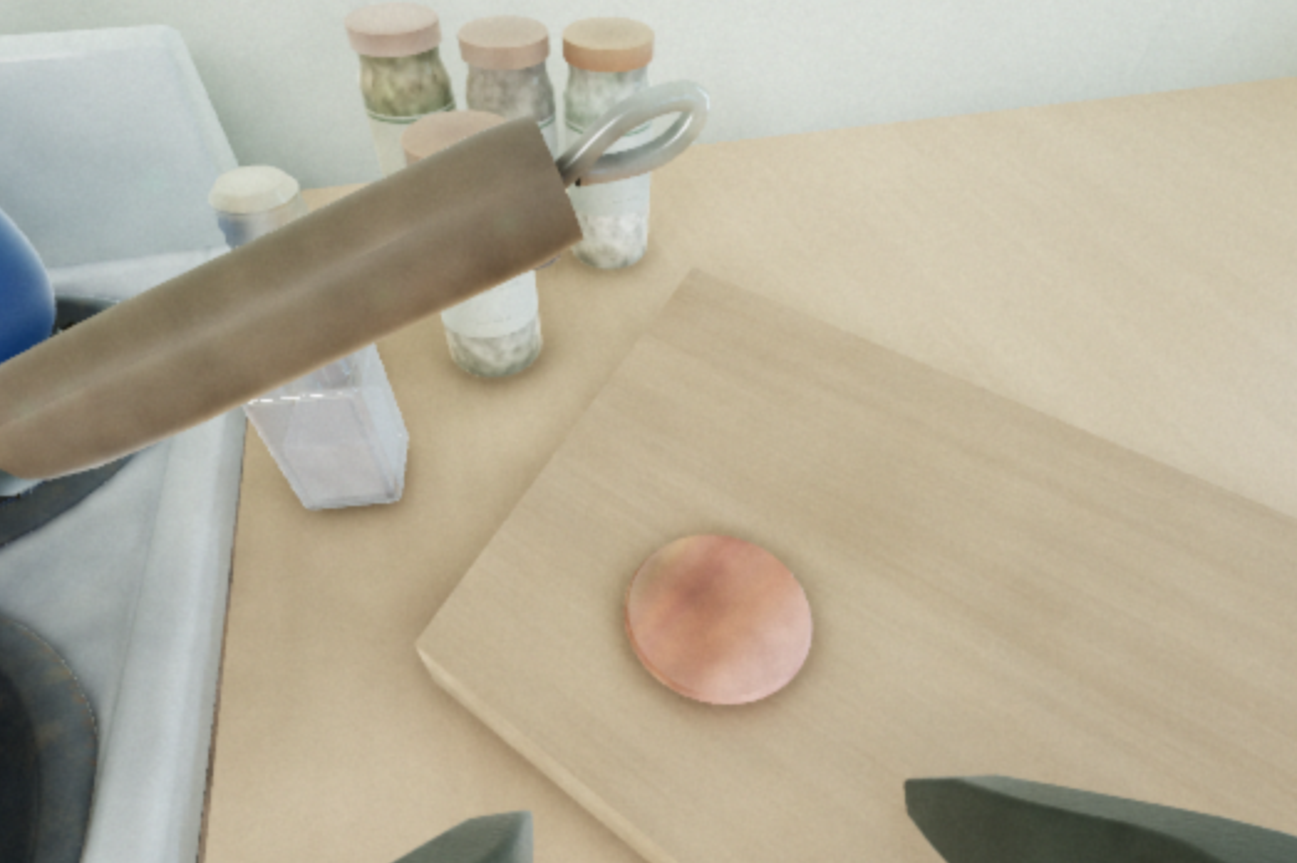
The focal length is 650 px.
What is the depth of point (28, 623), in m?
0.24
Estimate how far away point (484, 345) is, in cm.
31.5
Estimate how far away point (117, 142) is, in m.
0.35
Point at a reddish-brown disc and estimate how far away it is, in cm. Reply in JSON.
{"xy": [688, 636], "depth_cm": 20.6}
